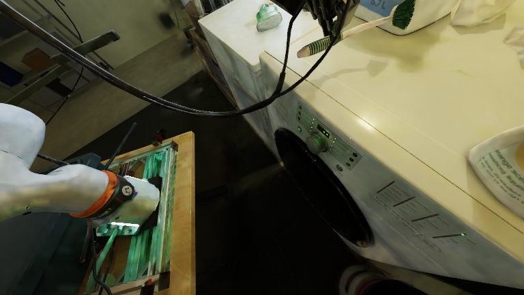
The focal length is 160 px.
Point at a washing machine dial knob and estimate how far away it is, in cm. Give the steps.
Position in the image: (315, 142)
Opposite edges: (311, 135), (320, 152)
Size in the image = sqrt((320 - 311)**2 + (152 - 135)**2) = 19 px
Actual size ~ 4.8 cm
Distance from the camera = focal length * actual size / size in the image = 160 * 4.8 / 19 = 40.4 cm
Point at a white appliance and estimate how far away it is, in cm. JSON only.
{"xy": [252, 97], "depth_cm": 93.7}
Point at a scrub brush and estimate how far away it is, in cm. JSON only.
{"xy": [406, 7], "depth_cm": 31.3}
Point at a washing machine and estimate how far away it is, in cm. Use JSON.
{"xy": [346, 225], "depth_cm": 50.2}
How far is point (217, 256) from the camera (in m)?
1.154
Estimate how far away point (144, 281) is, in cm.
44.3
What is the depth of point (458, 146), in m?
0.262
